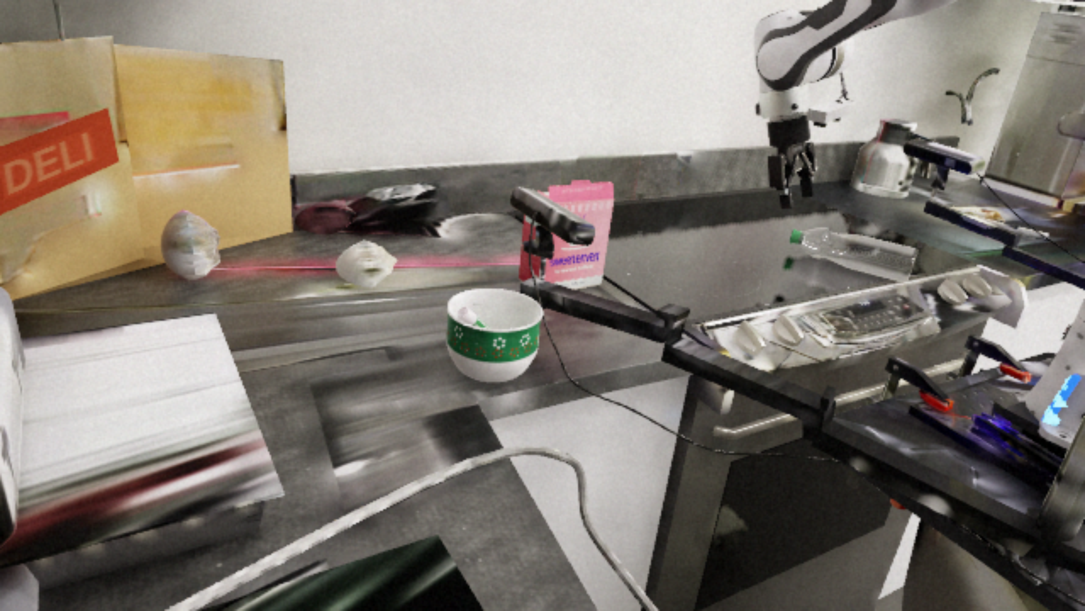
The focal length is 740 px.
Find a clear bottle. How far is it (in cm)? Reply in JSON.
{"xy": [833, 248], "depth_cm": 142.6}
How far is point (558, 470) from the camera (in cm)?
106.6
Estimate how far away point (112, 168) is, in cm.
109.6
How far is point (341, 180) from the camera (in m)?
1.36
